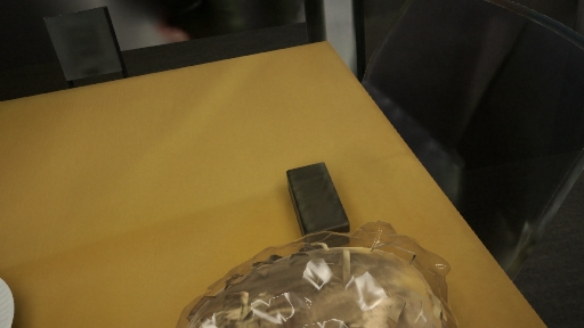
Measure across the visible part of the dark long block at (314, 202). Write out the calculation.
True span ≈ 5.4 cm
Opposite edges: (294, 208), (338, 195)
Apparent span = sqrt((338 - 294)^2 + (208 - 195)^2) = 46 px
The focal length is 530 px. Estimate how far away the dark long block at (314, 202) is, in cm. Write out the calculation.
Distance from the camera = focal length * true span / apparent span = 530 * 5.4 / 46 = 62.2 cm
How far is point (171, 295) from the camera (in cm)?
56.3
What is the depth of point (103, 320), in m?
0.54
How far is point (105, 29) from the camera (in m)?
1.20
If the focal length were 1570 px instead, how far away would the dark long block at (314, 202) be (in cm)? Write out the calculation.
Distance from the camera = focal length * true span / apparent span = 1570 * 5.4 / 46 = 184.3 cm
